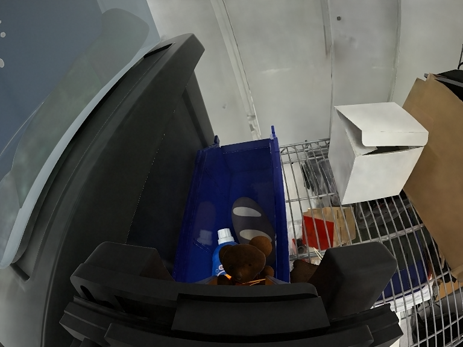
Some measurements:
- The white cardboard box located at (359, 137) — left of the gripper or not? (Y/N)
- N.
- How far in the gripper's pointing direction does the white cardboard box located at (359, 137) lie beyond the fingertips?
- 16.8cm.
